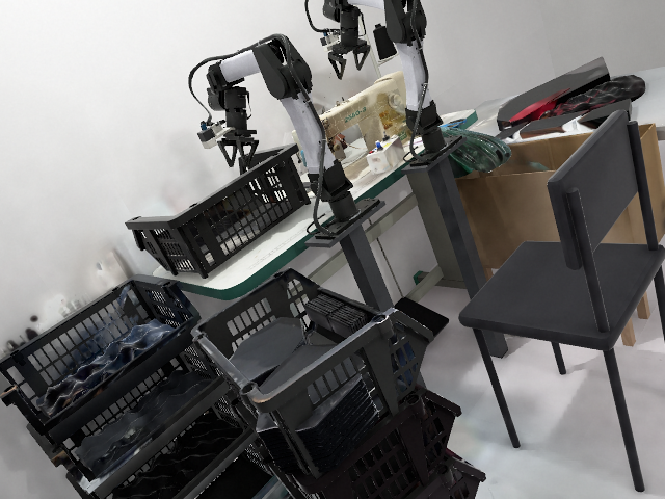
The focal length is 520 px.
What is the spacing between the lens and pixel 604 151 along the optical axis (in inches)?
41.84

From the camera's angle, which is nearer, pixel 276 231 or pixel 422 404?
pixel 422 404

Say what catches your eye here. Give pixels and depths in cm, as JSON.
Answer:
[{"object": "black chair", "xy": [597, 301], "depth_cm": 103.7}, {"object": "black crate", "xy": [185, 239], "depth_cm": 135.6}]

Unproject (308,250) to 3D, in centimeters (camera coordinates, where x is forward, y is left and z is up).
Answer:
(208.8, 9.8, -0.2)

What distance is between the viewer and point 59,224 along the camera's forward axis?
1.49 m

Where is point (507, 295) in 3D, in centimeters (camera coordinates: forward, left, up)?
(130.7, -43.9, -11.6)

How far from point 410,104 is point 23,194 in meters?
1.11

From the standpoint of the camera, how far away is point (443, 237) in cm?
222.0

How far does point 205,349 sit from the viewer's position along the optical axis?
1074 millimetres

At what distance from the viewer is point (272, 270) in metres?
1.33

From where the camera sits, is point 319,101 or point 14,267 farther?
point 319,101

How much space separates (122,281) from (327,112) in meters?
0.84

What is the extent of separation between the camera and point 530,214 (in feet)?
5.25

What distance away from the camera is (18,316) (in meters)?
1.43

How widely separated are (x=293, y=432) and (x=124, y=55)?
4.236 ft

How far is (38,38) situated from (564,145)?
161.0 cm

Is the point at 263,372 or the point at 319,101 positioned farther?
the point at 319,101

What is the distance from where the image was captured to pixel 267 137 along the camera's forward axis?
194.1 centimetres
